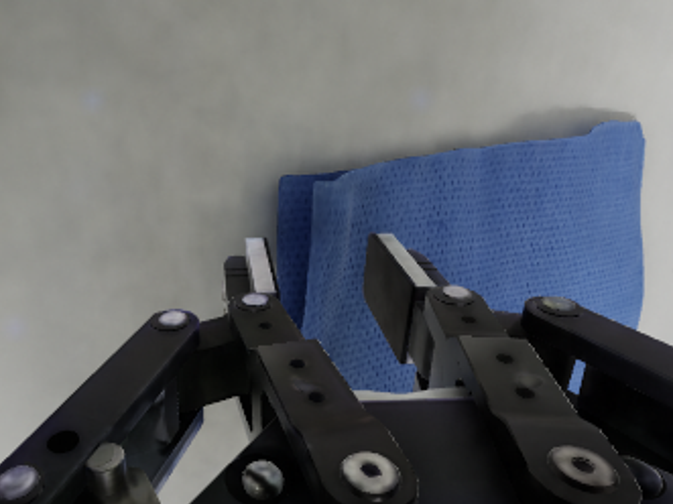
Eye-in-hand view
<question>how far away is the point at [586, 15] from the point at [633, 96]
I need it in inches. Answer in JSON.</question>
<answer>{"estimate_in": 2.5}</answer>
<question>How far would I have to move to get from the point at [285, 301] to the point at [647, 127] in a straight line? I need it in inches. Answer in JSON.</question>
<answer>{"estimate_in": 10.1}</answer>
<question>how far away is the point at [482, 47] from the camera in this shot
I need it in inches. Answer in JSON.</question>
<answer>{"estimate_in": 10.3}</answer>
<question>Distance from the point at [623, 230] to the point at [482, 47]? I need it in inches. Answer in JSON.</question>
<answer>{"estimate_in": 5.7}</answer>
